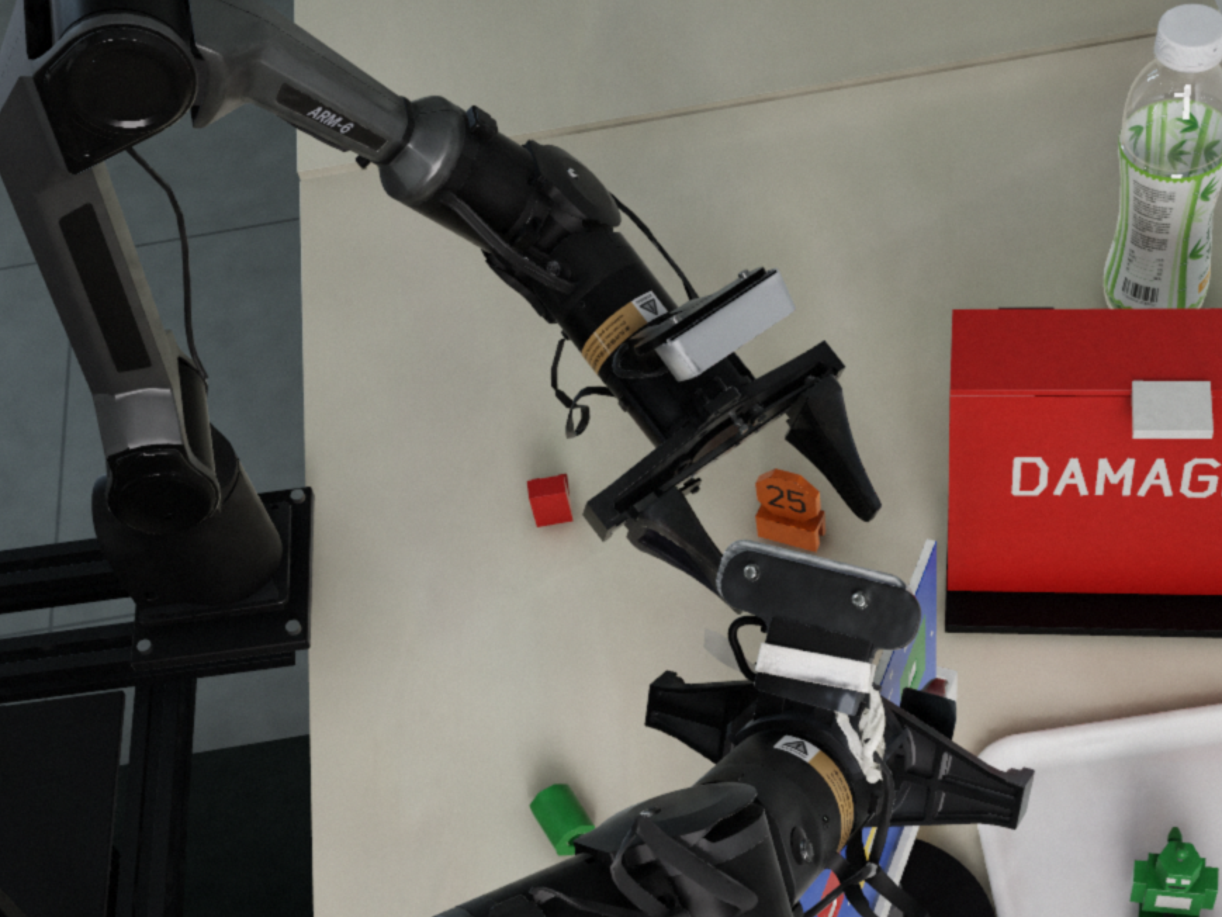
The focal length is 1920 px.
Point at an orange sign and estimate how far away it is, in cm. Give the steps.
Location: (785, 492)
Edges: (759, 501), (825, 517)
Span in pixels = √((825 - 759)² + (517 - 501)²) = 68 px
Physical span ≈ 4.2 cm
Depth = focal length · physical span / span in pixels = 1920 · 4.2 / 68 = 118.6 cm
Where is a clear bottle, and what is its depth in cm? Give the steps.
Location: (1176, 210)
Edges: (1121, 173), (1221, 184)
Span in pixels = √((1221 - 1121)² + (184 - 173)²) = 101 px
Physical span ≈ 6.1 cm
Depth = focal length · physical span / span in pixels = 1920 · 6.1 / 101 = 116.0 cm
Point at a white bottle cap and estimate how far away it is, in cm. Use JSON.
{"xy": [1208, 30], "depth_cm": 110.2}
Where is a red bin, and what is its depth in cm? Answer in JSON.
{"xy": [1163, 492], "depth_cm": 107.8}
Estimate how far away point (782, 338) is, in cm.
131.2
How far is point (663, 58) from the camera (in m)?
1.47
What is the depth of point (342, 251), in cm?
140.1
